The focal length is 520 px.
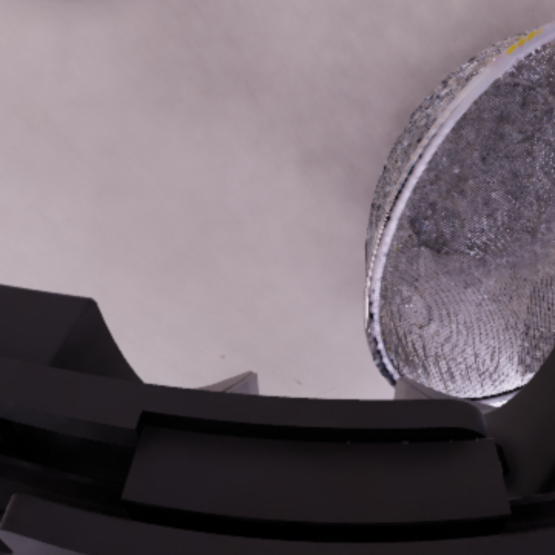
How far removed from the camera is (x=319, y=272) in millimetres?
289

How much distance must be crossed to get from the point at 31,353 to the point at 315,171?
8.48 inches

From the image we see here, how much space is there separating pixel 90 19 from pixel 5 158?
0.243 feet

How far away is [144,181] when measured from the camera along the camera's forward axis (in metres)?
0.23

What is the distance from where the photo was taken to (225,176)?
240mm

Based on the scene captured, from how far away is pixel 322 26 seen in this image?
20.7cm

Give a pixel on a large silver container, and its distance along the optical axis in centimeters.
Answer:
(409, 178), 16.9 centimeters

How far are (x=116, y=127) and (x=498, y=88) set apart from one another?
196mm

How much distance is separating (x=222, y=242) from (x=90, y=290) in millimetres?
75

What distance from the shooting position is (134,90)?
8.10 inches

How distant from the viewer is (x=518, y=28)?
22.7 cm

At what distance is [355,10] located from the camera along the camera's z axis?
205 millimetres

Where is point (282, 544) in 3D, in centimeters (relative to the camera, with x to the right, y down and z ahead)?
(0.0, 1.9, 3.3)

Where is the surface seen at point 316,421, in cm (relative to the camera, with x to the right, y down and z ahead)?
(0.3, 1.2, 4.1)

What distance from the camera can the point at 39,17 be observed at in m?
0.18
